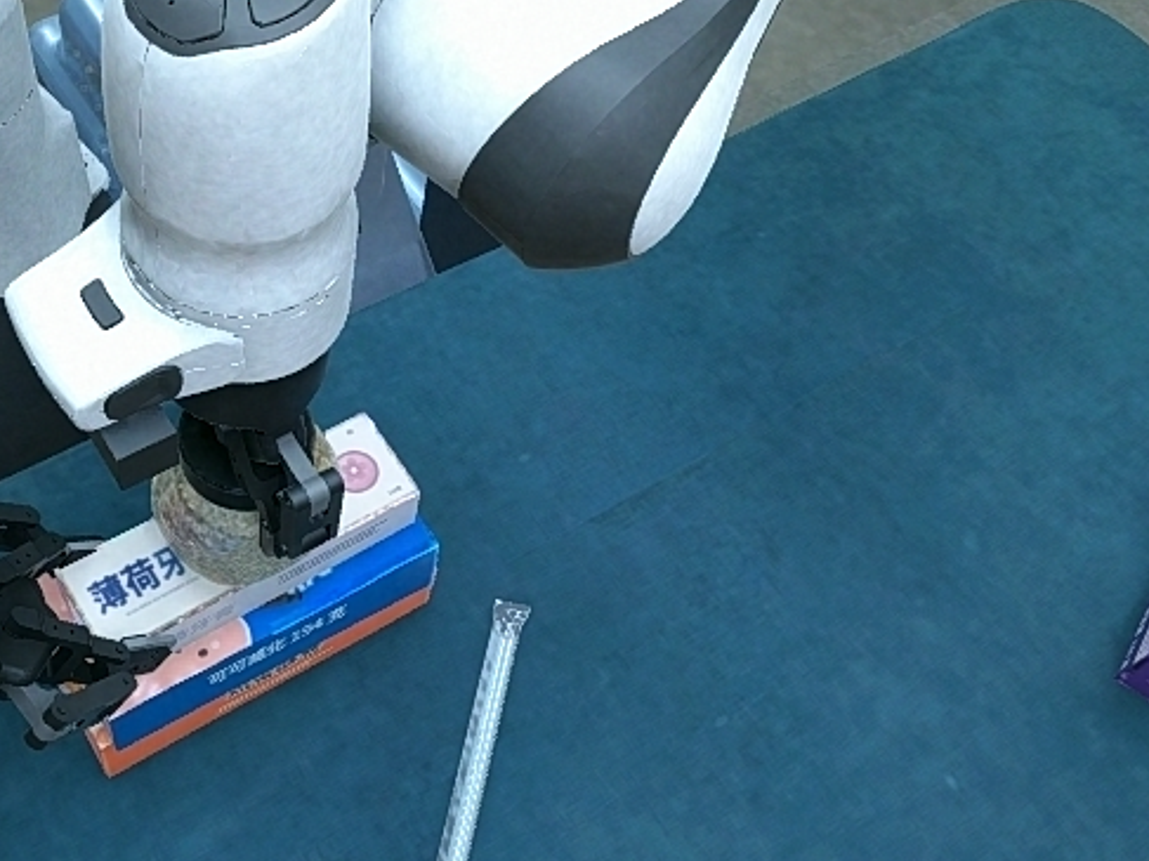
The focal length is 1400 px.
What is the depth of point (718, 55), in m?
0.457
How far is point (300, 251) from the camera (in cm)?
48.7
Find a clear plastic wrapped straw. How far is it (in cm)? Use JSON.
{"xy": [477, 737], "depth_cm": 85.0}
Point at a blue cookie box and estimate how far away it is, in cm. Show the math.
Position in the image: (272, 642)
Endpoints: (106, 731), (436, 541)
Apparent size = sqrt((436 - 106)**2 + (731 - 541)**2) = 381 px
Physical size ~ 21.0 cm
Depth = focal length * physical size / apparent size = 1400 * 21.0 / 381 = 77.2 cm
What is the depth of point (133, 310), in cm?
51.5
